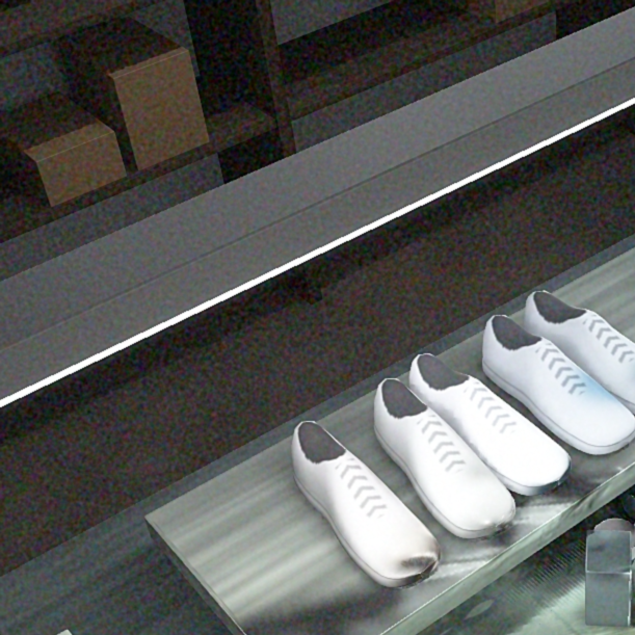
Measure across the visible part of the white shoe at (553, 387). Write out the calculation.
Physical size ~ 9.2 cm
Opposite edges: (532, 413), (574, 363)
Size in the image = sqrt((574 - 532)**2 + (413 - 363)**2) = 65 px
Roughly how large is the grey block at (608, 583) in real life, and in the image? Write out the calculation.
Physical size ~ 13.4 cm
Opposite edges: (608, 530), (608, 626)
Size in the image = 626 - 530 = 96 px
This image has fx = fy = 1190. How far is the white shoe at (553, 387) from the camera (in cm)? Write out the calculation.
Depth = focal length * physical size / size in the image = 1190 * 9.2 / 65 = 168.4 cm
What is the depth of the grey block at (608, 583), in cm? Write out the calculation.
Depth = focal length * physical size / size in the image = 1190 * 13.4 / 96 = 166.1 cm
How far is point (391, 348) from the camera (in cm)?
316.4
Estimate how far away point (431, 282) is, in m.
3.380
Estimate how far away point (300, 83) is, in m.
3.152
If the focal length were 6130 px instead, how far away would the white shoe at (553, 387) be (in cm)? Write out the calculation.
Depth = focal length * physical size / size in the image = 6130 * 9.2 / 65 = 867.6 cm
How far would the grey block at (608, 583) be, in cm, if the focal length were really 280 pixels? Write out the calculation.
Depth = focal length * physical size / size in the image = 280 * 13.4 / 96 = 39.1 cm
